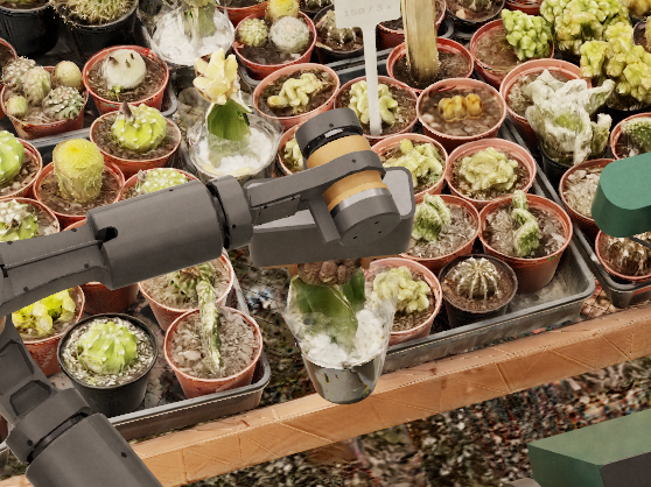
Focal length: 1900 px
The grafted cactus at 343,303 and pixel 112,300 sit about 0.36 m from each other.
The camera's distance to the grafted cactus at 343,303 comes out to 1.73 m.
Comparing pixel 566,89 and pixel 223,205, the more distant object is pixel 566,89.
